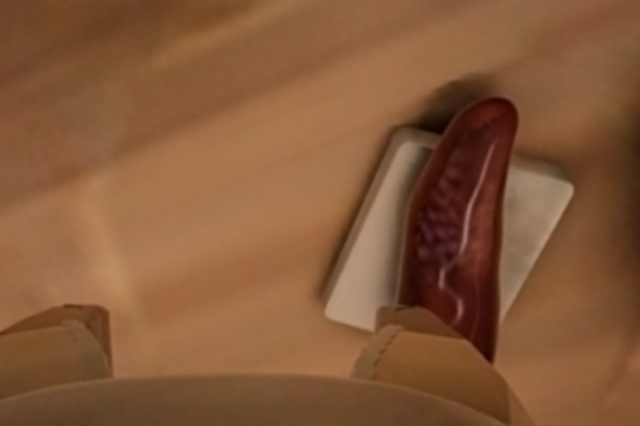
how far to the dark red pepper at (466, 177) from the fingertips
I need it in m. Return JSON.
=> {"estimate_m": 0.121}
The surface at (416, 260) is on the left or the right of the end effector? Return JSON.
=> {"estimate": "right"}
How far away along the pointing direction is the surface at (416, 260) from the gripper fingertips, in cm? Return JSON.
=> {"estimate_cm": 10.4}
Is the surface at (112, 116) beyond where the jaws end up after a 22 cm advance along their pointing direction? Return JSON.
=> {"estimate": false}
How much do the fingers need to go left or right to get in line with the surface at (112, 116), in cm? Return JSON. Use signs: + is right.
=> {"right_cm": -6.1}
